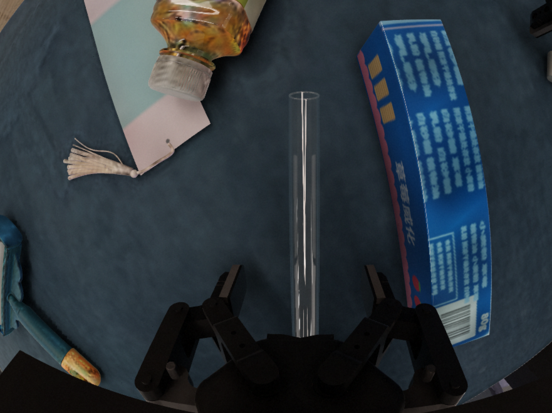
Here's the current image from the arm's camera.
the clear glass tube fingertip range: 5.6 cm
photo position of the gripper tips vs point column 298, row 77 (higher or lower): lower
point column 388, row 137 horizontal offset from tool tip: right by 5.4 cm
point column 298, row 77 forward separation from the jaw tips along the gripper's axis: 4.5 cm
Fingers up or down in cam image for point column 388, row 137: up
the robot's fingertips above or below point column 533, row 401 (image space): above
